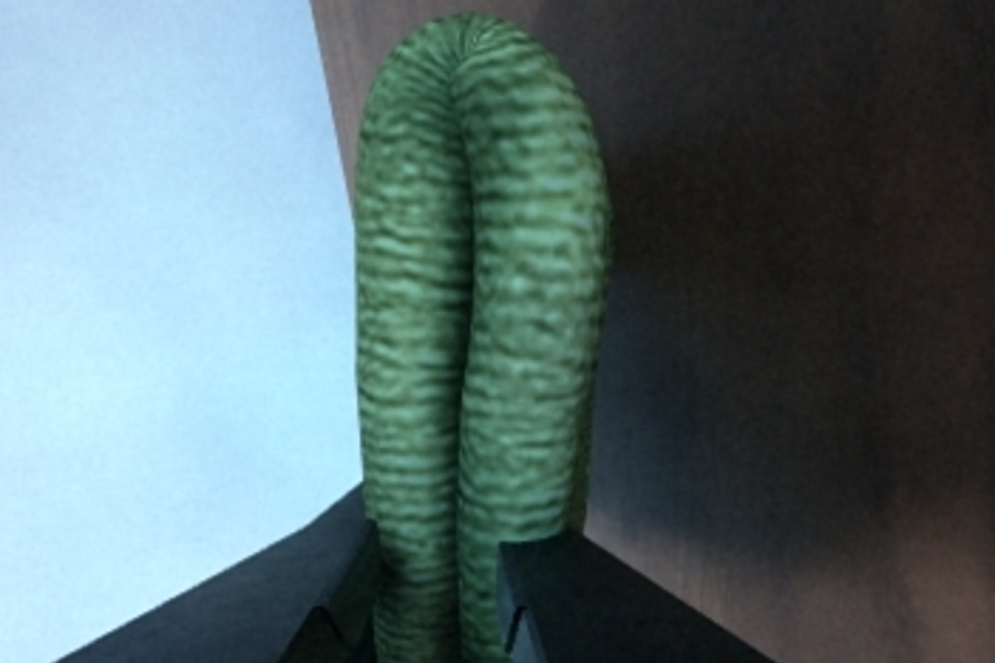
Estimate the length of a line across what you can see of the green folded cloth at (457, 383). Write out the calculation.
Physical size ~ 2.8 cm
Opposite edges: (357, 383), (594, 383)
Size in the image = 594 - 357 = 237 px
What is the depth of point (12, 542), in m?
0.38
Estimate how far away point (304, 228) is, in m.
0.38
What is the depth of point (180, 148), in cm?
34.0
